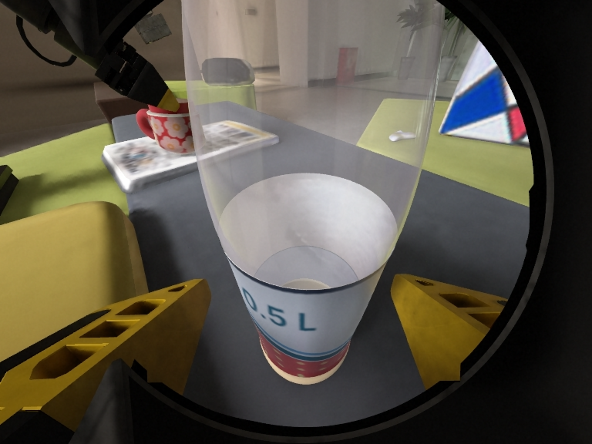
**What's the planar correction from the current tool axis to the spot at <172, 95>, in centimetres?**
20.4 to the left, 10.5 up

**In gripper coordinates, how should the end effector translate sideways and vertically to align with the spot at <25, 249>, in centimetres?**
25.1 to the left, 3.3 down

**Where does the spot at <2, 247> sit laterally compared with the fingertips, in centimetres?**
27.8 to the left

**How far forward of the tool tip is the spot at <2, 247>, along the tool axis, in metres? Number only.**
0.078

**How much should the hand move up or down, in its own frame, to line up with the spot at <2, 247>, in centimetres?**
3.3 down

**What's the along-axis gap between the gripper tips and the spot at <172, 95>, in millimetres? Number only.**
308

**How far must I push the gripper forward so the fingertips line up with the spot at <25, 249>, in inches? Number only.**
2.9

